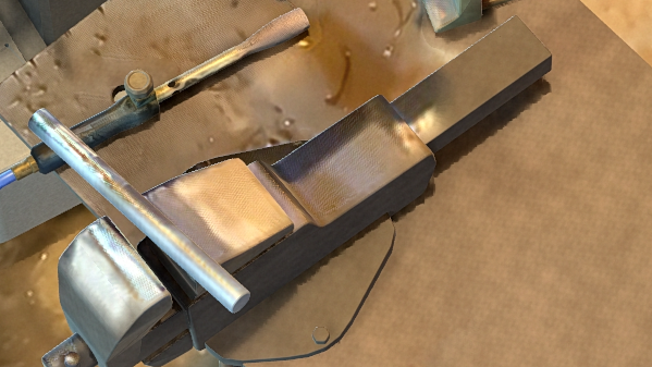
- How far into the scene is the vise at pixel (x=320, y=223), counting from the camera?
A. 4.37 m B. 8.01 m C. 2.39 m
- C. 2.39 m
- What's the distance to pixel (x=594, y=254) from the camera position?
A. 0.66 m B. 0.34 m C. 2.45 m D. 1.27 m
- C. 2.45 m
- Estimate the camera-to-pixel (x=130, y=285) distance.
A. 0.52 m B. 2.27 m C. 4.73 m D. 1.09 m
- B. 2.27 m
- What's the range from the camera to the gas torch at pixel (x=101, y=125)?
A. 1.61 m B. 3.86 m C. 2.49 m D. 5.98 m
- C. 2.49 m
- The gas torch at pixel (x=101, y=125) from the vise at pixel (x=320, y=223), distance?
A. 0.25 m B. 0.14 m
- A. 0.25 m
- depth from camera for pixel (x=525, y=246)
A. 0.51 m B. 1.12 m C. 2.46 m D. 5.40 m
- C. 2.46 m
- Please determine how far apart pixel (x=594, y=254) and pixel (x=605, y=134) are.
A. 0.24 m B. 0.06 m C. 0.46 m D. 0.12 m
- D. 0.12 m
